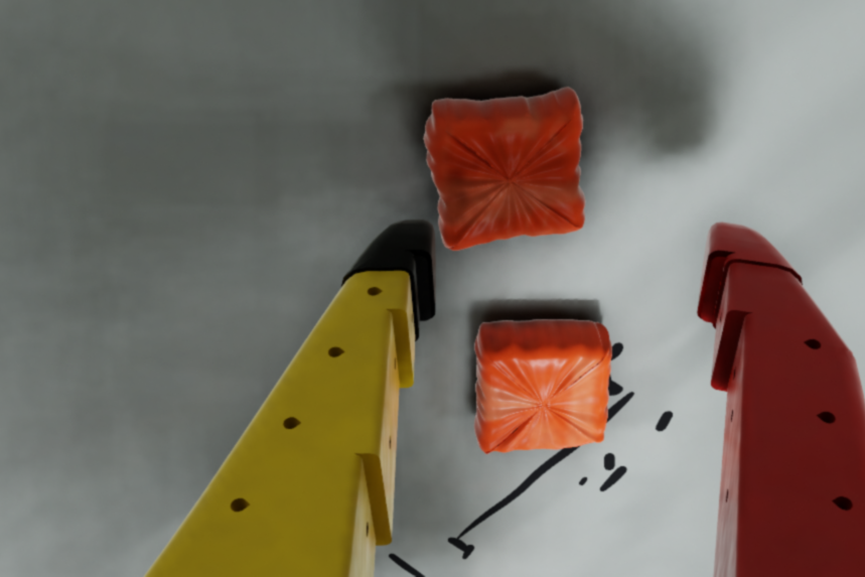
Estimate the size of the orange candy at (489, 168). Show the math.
Actual span ≈ 2.0 cm
Endpoints: (432, 177), (580, 155)
Span in the image = √((580 − 432)² + (177 − 155)²) = 150 px
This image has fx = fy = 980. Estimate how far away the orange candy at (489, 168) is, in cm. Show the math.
Depth = focal length × actual span ÷ span in the image = 980 × 2.0 ÷ 150 = 13.1 cm
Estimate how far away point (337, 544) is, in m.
0.085
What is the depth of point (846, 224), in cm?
14.8
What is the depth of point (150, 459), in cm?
16.0
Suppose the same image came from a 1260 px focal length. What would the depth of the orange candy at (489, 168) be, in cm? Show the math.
Depth = focal length × actual span ÷ span in the image = 1260 × 2.0 ÷ 150 = 16.8 cm
